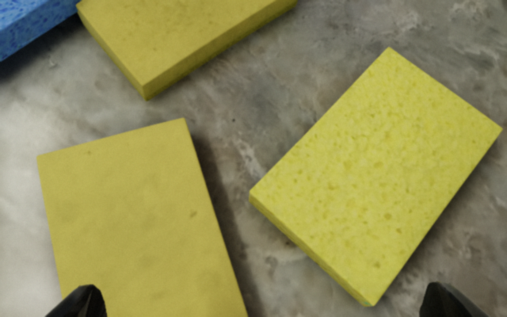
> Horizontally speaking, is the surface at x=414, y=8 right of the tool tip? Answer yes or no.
yes
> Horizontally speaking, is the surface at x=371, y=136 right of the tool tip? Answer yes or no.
yes
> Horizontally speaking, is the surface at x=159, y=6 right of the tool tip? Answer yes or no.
no
